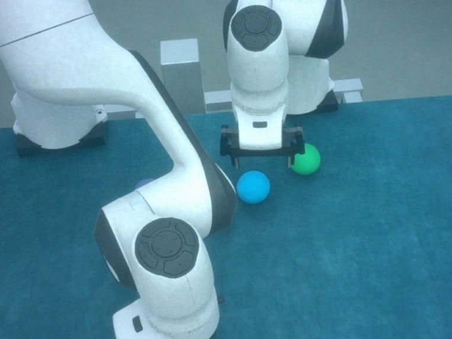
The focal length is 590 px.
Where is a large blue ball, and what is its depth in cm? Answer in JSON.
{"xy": [247, 190], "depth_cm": 109.4}
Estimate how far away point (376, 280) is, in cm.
103.3
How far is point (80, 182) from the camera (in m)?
1.16
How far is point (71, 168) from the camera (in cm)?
118.7
